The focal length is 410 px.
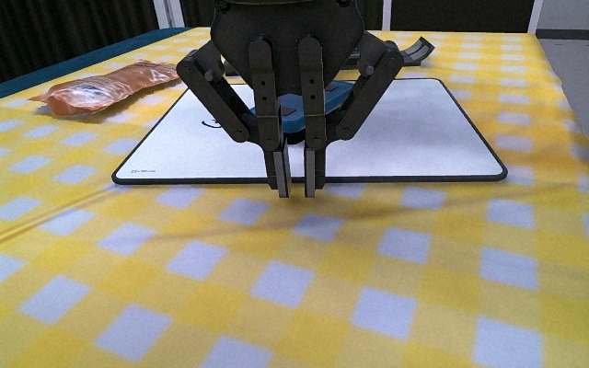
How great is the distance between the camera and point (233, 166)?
1.075 feet

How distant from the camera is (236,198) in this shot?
297mm

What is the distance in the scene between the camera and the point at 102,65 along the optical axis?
2.079 ft

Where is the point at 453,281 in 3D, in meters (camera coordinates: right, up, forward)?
(0.084, -0.052, 0.217)

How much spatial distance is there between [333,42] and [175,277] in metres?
0.157

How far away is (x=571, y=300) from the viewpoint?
0.203 meters

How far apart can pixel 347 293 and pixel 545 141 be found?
9.65 inches

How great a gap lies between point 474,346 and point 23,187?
1.109ft

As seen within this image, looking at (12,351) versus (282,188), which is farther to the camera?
(282,188)

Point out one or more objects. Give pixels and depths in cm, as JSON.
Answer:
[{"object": "black folded stand", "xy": [409, 60], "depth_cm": 54.5}]

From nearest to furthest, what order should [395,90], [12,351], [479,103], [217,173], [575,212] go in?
[12,351] < [575,212] < [217,173] < [479,103] < [395,90]

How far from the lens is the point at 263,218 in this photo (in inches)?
10.80

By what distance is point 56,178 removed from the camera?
1.102 feet

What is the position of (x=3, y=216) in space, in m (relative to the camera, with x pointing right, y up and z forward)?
(-0.209, -0.023, 0.293)

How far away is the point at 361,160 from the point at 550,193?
0.435ft

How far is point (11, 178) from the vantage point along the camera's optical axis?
341mm

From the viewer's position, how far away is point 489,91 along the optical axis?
1.480ft

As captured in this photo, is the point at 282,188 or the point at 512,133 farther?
the point at 512,133
